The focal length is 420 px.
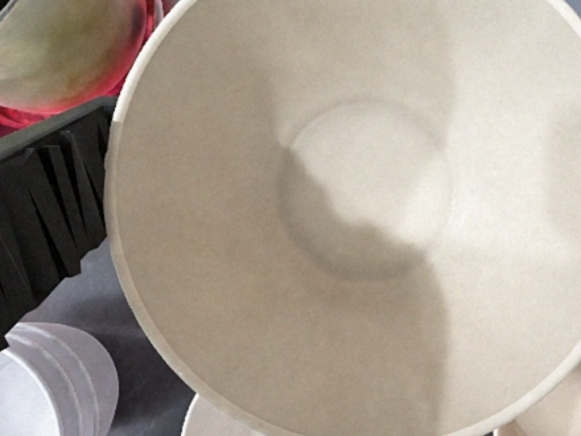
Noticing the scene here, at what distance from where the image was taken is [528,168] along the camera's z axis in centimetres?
8.9

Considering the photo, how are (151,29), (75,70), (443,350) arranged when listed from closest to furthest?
1. (443,350)
2. (75,70)
3. (151,29)

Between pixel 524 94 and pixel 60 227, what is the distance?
0.293 ft

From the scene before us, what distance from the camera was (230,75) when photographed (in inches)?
3.75

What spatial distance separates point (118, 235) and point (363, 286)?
0.061 metres

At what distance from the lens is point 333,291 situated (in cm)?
11.2

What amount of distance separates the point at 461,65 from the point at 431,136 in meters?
0.022

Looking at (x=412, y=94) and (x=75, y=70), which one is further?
(x=75, y=70)

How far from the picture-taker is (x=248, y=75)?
99mm

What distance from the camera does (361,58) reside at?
10.4 cm

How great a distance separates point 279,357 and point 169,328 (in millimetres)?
23

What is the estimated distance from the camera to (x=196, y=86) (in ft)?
0.295

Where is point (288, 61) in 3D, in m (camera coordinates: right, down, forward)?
(0.000, -0.039, 0.102)

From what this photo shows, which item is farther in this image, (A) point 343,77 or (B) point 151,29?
(B) point 151,29

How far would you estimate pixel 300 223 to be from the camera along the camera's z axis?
0.117 meters

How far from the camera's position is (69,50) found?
209mm

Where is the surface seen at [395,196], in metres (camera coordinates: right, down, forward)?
(0.029, -0.006, 0.113)
